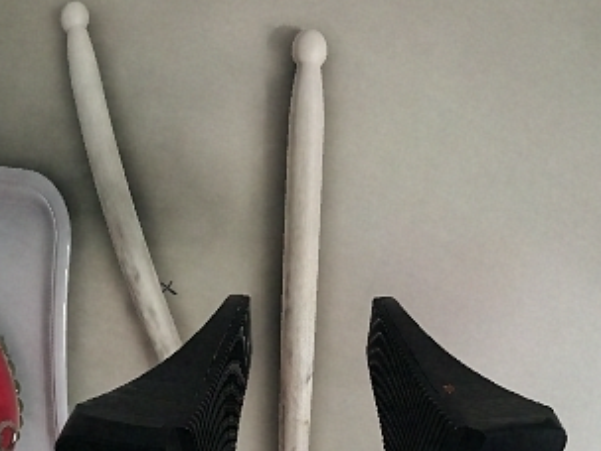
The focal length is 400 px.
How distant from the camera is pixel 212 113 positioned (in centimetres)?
17.6

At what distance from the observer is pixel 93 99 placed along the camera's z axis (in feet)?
0.528

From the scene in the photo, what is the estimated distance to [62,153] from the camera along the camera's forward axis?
17.5cm

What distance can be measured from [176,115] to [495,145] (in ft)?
0.491

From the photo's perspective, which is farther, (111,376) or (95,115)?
(111,376)

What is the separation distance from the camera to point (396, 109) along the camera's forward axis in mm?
177

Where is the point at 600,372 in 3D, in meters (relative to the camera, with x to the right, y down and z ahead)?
(0.182, 0.084, 0.186)

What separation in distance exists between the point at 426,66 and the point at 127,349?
19.8 cm

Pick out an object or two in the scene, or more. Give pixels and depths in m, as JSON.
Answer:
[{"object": "wooden drumstick", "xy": [293, 374], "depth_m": 0.167}]

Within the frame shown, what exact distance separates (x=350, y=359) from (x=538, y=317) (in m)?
0.103

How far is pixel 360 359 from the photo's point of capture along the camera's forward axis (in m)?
0.183

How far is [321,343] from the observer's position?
0.597 ft

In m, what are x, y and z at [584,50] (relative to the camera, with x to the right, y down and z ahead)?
(0.157, -0.104, 0.175)

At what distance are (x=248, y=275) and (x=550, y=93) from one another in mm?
180

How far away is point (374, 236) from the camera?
7.07 inches

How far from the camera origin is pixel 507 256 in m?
0.181
